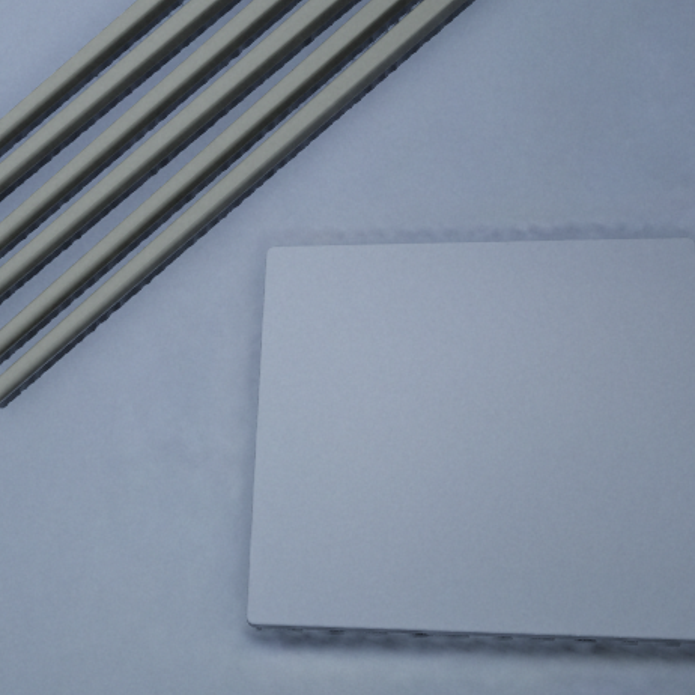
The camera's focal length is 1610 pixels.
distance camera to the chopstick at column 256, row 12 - 363 millimeters.
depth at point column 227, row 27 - 362 millimeters.
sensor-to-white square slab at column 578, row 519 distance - 313 millimeters.
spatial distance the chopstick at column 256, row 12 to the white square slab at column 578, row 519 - 137 millimeters.
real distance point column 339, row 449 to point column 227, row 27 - 104 millimeters.
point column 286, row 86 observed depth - 355 millimeters.
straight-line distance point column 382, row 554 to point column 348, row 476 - 18 millimeters.
